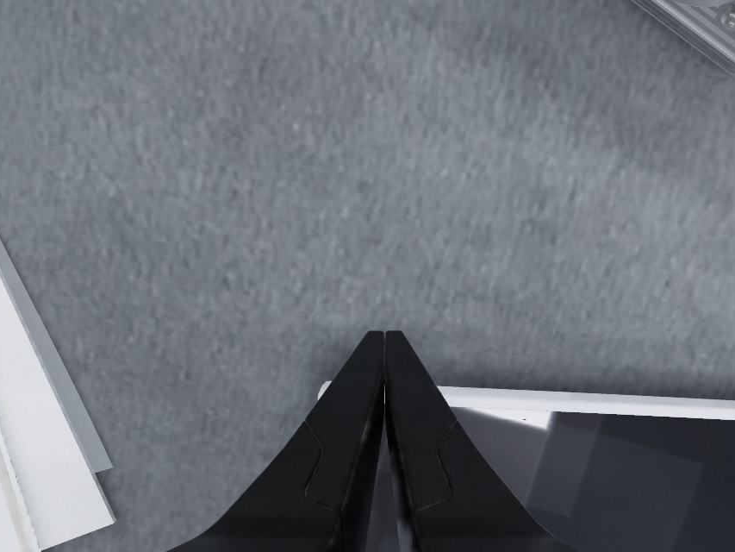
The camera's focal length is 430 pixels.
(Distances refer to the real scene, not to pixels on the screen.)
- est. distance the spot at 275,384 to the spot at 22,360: 3 in
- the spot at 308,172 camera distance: 6 in
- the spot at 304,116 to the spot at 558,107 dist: 3 in
